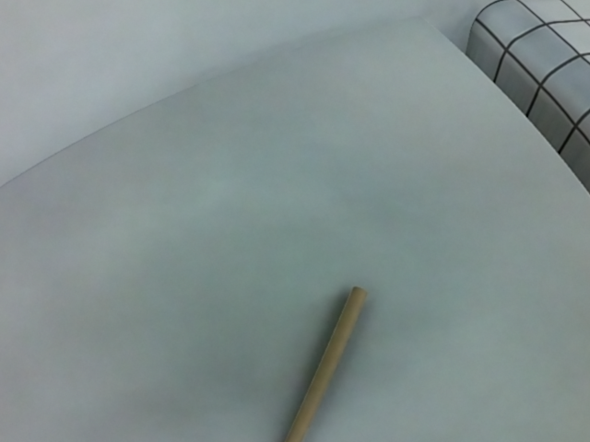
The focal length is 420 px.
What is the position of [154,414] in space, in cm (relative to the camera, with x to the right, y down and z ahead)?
(-6.0, 8.0, 15.5)

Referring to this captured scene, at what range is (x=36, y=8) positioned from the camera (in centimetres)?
16.7

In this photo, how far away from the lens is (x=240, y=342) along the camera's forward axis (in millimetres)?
168

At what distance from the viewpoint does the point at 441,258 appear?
175 millimetres

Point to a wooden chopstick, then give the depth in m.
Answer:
(332, 349), 0.155 m

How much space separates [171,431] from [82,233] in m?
0.12

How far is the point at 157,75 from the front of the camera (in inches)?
9.29

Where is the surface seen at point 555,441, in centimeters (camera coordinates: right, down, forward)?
(10.6, 8.6, 12.8)

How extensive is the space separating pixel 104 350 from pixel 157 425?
0.04 m

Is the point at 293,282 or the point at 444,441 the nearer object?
the point at 444,441

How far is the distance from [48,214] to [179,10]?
139mm

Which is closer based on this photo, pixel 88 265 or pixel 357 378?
pixel 357 378

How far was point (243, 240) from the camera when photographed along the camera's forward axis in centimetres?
19.2

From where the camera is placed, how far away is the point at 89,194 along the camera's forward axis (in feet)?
0.72

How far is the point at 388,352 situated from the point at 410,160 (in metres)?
0.10

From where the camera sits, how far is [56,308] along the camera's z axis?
0.19 meters

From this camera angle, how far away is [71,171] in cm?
23.3

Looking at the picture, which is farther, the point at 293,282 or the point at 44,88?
the point at 44,88
